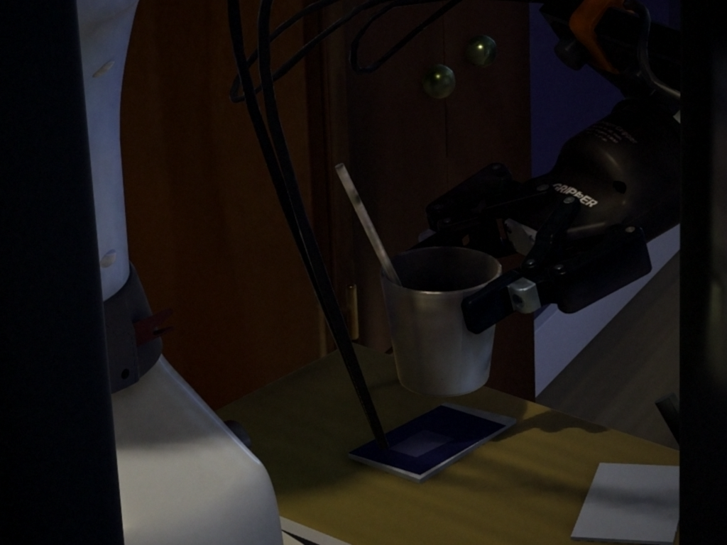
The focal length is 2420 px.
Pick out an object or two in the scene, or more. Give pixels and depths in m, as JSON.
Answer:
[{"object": "thin rod", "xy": [385, 265], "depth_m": 1.340}, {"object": "booklet", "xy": [423, 436], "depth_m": 1.384}, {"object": "cup", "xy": [439, 363], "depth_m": 1.338}, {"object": "pale leaflet", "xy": [625, 514], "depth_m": 1.293}]

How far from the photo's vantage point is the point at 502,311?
4.360 ft

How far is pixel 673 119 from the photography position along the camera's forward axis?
1377 mm

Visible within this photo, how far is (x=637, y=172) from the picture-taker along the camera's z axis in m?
1.364

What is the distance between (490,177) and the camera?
4.656 ft

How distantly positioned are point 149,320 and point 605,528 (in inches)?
12.50

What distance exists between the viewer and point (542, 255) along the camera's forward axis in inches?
52.39

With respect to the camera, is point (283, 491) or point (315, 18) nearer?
point (283, 491)

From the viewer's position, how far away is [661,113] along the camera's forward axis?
1.379 metres

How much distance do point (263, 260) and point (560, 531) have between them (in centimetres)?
59.2

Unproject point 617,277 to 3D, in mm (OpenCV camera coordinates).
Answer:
(139, 3, 1327)

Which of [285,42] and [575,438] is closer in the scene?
[575,438]

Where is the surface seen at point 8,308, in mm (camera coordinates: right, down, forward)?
(-77, 8, 523)

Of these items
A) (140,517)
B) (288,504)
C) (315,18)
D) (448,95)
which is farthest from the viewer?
(448,95)

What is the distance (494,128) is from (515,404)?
2.018ft

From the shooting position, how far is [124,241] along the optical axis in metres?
1.097

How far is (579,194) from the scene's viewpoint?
54.37 inches

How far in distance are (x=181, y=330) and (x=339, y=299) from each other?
145 mm
